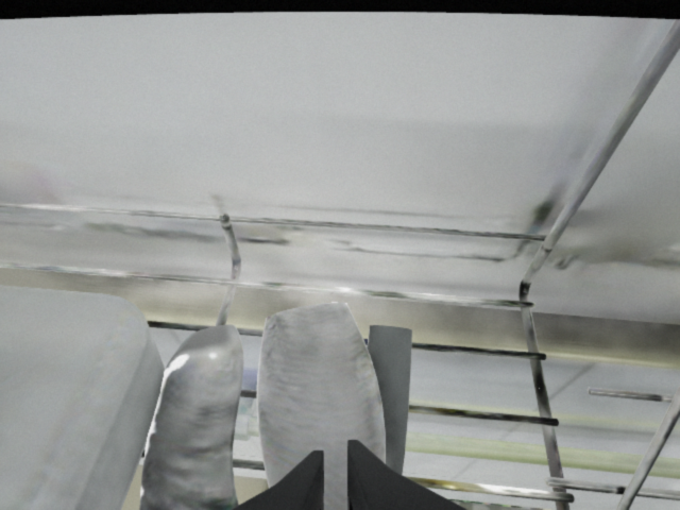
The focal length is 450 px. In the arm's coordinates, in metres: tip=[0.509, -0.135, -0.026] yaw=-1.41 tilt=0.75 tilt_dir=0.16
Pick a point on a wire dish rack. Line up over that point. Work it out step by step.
Wire dish rack: at (633, 104)
Going straight down, the gripper lands at: (336, 486)
Offset right in the picture ≈ 0.085 m
Offset up in the picture ≈ 0.086 m
Picture right, in the arm's axes = (cos(yaw), sin(yaw)) = (cos(-1.41), sin(-1.41)) = (0.160, -0.987)
Picture up, in the arm's axes = (-sin(yaw), cos(yaw)) = (0.987, 0.160)
Move = offset right × picture right + offset up × picture up = 0.085 × (0.160, -0.987) + 0.086 × (0.987, 0.160) = (0.098, -0.070) m
Target = tip + move = (0.509, -0.135) + (0.098, -0.070) = (0.607, -0.205) m
Distance to move = √(0.098² + (-0.070)²) = 0.120 m
Lined up already (within 0.02 m)? 0.120 ≥ 0.02, so no
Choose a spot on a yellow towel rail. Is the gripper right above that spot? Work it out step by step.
Yellow towel rail: at (475, 445)
Going straight down, the gripper lands at: (336, 486)
Offset right in the picture ≈ 0.097 m
Offset up in the picture ≈ 0.047 m
Picture right, in the arm's axes = (cos(yaw), sin(yaw)) = (cos(-1.41), sin(-1.41)) = (0.160, -0.987)
Picture up, in the arm's axes = (-sin(yaw), cos(yaw)) = (0.987, 0.160)
Move = offset right × picture right + offset up × picture up = 0.097 × (0.160, -0.987) + 0.047 × (0.987, 0.160) = (0.062, -0.088) m
Target = tip + move = (0.509, -0.135) + (0.062, -0.088) = (0.571, -0.223) m
Distance to move = √(0.062² + (-0.088)²) = 0.108 m
Lined up (within 0.02 m)? 0.108 ≥ 0.02, so no
